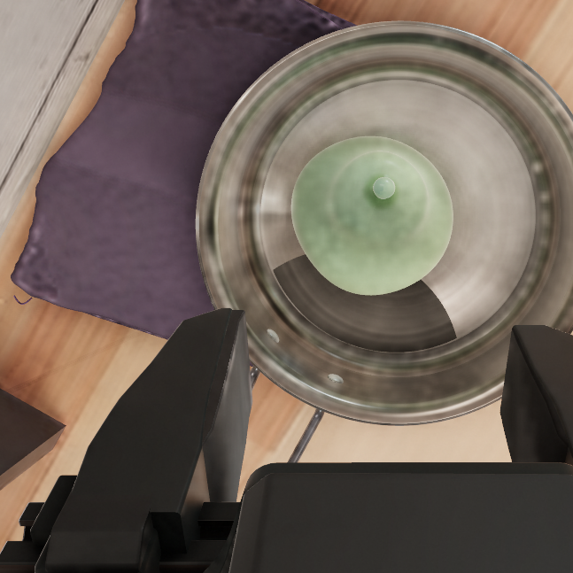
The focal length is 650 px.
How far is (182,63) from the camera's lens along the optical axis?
0.183 metres

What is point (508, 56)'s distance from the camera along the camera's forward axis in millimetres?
141

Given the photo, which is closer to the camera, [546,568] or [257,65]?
[546,568]

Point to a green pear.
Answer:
[343, 223]

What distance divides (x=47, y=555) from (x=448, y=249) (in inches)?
5.24

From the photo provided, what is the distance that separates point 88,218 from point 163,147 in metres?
0.031

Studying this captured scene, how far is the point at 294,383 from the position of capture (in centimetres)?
16.8

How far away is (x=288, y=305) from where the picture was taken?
191mm

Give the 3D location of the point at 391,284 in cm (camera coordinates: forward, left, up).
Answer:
(16.0, -2.6, 0.1)

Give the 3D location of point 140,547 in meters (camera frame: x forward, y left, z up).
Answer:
(0.077, 0.017, -0.030)

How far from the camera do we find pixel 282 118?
178mm

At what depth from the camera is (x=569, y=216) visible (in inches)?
6.24

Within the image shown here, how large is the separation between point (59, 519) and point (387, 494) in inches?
1.87

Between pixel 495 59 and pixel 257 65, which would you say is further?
pixel 257 65

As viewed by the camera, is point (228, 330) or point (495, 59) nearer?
point (228, 330)

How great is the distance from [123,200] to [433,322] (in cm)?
9.7

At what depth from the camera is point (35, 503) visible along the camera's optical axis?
9.2cm

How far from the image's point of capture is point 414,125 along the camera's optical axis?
0.174 meters
